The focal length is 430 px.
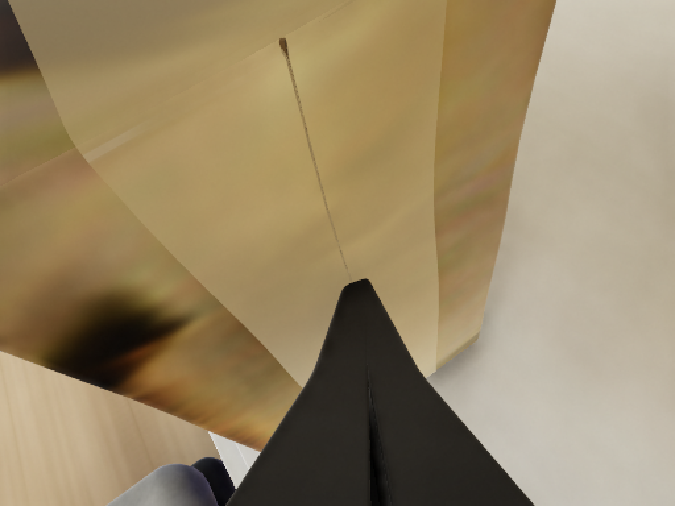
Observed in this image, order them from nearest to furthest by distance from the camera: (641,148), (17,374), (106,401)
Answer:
(641,148) → (106,401) → (17,374)

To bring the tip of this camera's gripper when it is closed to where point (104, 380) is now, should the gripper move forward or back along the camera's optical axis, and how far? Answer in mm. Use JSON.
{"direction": "back", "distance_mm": 31}

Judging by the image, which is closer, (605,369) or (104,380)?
(104,380)

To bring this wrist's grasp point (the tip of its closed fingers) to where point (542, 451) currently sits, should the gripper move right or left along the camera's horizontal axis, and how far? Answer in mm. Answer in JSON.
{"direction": "right", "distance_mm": 70}

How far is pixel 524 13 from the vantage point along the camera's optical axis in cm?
6.3

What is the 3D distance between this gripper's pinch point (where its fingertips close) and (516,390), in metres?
0.109

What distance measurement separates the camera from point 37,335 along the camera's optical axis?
0.174ft

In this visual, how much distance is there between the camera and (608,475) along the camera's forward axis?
0.494 feet

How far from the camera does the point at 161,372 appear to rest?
2.82 inches

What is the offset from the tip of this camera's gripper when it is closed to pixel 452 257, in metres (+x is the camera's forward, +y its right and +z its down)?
(0.012, 0.025, -0.008)

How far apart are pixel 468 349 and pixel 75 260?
0.163 metres

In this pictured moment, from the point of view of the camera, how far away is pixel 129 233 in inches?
1.97

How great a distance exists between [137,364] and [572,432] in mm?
157

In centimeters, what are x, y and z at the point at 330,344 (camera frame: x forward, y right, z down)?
(6.7, -0.1, 1.4)

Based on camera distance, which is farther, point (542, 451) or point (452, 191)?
point (542, 451)

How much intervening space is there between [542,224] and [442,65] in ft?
0.553

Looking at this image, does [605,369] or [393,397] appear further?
[605,369]

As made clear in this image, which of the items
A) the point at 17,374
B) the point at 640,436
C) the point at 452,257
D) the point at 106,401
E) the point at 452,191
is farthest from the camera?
the point at 17,374

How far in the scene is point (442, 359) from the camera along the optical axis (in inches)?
6.68

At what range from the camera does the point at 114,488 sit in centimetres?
66.6

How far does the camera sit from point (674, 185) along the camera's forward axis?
0.206 meters

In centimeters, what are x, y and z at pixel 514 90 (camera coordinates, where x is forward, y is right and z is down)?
(7.5, 3.1, -2.8)

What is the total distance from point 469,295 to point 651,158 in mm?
153

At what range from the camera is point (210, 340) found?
2.87 inches

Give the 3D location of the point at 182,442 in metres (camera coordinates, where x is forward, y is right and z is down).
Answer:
(0.684, -0.244, 0.298)

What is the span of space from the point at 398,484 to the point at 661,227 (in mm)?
210

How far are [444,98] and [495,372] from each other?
13.9 centimetres
